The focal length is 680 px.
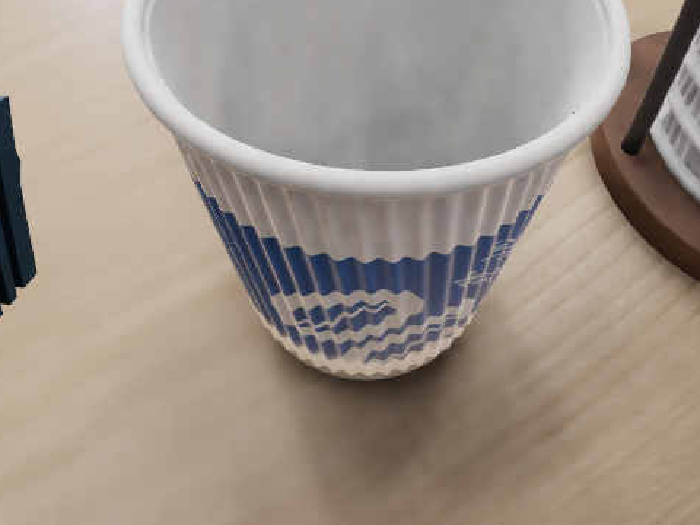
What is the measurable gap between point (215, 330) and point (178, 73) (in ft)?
0.25

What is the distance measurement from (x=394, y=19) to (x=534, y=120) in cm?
3.9

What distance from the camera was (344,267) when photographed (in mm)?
102

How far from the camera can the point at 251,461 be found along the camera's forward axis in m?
0.15

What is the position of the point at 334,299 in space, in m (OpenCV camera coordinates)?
(-0.003, 0.006, 0.116)

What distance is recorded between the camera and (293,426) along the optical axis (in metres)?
0.16

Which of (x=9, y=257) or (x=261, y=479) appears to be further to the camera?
(x=261, y=479)

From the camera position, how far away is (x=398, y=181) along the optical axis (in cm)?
7.7

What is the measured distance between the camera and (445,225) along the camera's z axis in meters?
0.09

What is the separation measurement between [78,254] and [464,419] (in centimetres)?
11.3

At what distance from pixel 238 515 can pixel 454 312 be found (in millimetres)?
68

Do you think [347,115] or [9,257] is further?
[347,115]

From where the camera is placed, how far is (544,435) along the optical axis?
155 millimetres

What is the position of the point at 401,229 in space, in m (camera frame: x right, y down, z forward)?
(0.007, -0.004, 0.092)

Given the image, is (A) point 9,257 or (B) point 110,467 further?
(B) point 110,467

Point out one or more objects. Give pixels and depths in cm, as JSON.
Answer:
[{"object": "cup holder", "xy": [690, 226], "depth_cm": 17.2}]

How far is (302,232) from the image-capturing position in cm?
9.4

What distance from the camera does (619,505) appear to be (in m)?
0.14
